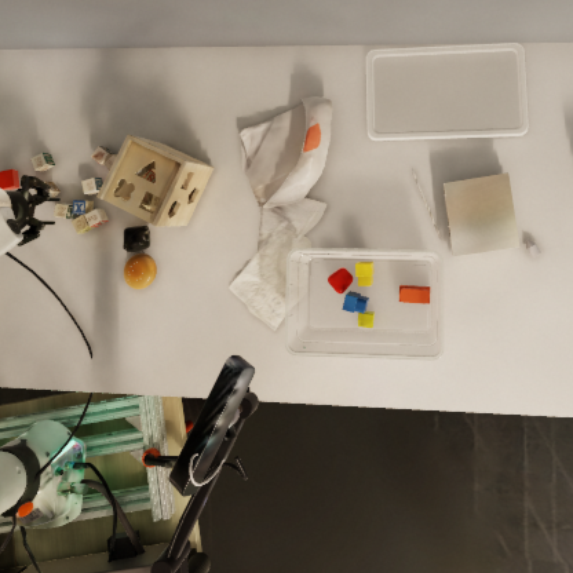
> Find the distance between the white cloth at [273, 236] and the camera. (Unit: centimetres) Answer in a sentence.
The white cloth at [273, 236] appears at a camera distance of 125.0 centimetres.
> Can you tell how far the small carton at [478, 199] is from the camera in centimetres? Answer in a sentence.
The distance from the camera to the small carton at [478, 199] is 107.7 centimetres.
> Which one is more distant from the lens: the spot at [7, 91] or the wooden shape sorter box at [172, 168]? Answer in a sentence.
Between the spot at [7, 91] and the wooden shape sorter box at [172, 168], the object deeper in the scene is the spot at [7, 91].
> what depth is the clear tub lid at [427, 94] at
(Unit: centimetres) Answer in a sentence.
Seen from the camera, the clear tub lid at [427, 94] lies at a depth of 112.5 centimetres.
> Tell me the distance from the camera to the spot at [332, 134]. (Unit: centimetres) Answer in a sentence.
Relative to the camera, the spot at [332, 134] sits at a depth of 119.2 centimetres.
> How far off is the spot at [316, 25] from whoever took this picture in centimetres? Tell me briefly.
The spot at [316, 25] sits 103.9 centimetres from the camera.
